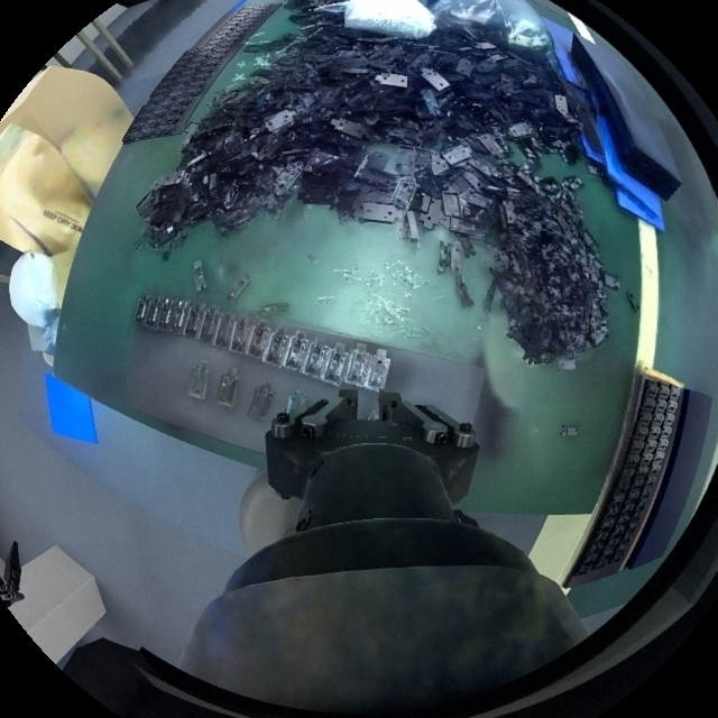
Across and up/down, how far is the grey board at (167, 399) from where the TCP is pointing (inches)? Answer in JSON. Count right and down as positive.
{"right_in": -8.4, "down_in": 1.0}
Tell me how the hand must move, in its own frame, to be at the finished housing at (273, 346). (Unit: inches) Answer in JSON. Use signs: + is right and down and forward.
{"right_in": -3.4, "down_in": -1.2, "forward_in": 1.4}
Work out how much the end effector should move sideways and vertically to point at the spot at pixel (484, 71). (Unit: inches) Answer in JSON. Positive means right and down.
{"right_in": 6.1, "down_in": -15.4}
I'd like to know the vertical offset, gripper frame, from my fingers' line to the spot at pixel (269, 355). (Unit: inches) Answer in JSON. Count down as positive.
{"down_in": -0.9}
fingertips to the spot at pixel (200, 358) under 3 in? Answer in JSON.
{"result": false}
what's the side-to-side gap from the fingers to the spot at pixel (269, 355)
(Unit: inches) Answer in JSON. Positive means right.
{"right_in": -3.5}
